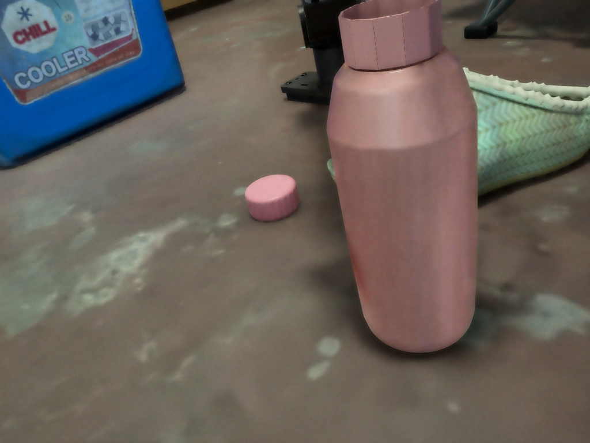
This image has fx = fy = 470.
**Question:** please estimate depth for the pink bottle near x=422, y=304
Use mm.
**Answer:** 275 millimetres.

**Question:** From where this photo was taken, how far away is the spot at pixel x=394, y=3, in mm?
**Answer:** 240 millimetres.

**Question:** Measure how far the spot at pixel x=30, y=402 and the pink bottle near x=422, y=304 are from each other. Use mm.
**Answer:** 285 millimetres.

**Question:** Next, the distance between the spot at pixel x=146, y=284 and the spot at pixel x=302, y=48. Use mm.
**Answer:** 747 millimetres.

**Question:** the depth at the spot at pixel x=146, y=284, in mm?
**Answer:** 430 millimetres.

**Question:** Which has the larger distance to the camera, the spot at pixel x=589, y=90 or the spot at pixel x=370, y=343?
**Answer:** The spot at pixel x=589, y=90.

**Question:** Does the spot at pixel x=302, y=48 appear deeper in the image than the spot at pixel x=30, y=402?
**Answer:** Yes.

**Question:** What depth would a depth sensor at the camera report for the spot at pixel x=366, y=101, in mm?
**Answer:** 219 millimetres.

